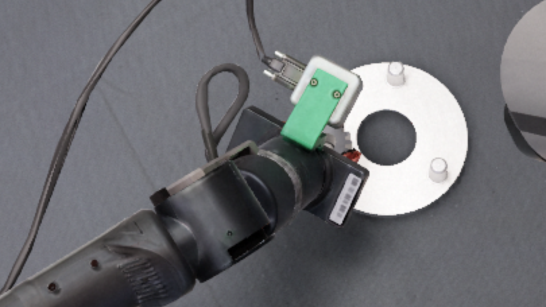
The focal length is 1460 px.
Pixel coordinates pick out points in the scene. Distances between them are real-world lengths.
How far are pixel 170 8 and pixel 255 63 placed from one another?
9.3 cm

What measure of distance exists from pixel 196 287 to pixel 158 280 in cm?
24.5

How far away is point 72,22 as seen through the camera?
4.228 ft

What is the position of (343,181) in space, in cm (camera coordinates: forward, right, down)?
(110.3, 5.3, 2.1)

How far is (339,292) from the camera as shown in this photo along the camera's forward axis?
119.5cm

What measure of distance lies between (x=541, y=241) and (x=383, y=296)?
0.139m

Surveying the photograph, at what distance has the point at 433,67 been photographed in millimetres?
1256

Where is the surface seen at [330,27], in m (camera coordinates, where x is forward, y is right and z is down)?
(1.274, 0.051, -0.110)

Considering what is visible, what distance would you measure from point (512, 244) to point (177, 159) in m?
0.291

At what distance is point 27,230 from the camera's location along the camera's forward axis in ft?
4.027

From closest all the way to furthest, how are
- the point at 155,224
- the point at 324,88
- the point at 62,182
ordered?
the point at 155,224 → the point at 324,88 → the point at 62,182

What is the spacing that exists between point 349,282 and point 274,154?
0.198 m

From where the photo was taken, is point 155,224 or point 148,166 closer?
point 155,224

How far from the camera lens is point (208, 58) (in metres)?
1.270

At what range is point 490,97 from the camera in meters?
1.245

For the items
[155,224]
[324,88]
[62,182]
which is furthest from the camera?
[62,182]

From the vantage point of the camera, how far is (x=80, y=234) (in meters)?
1.224

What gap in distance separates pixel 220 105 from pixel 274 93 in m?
0.048

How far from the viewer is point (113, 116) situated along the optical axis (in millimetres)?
1257

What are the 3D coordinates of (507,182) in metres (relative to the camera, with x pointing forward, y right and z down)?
(1.219, 0.197, 0.024)

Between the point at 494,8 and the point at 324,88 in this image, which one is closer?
the point at 324,88

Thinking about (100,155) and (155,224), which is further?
(100,155)

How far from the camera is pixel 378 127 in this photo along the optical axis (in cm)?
124.1
